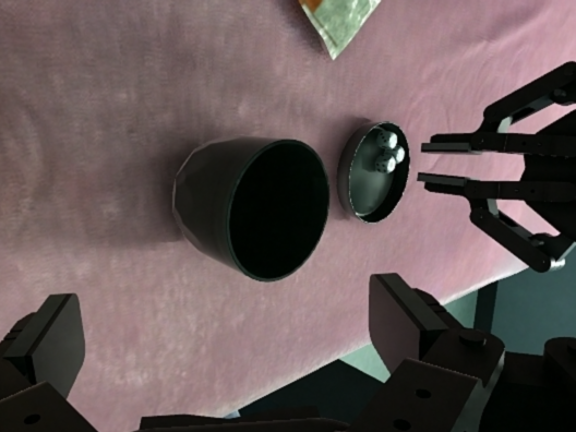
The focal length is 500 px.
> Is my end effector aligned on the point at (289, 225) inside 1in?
no
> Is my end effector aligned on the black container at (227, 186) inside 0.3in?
no
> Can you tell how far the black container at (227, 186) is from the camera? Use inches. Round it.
Looks like 9in.
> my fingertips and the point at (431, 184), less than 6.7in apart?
no
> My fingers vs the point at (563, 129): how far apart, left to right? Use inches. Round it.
Something like 8in to the right.
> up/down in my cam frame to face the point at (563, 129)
Shift up.
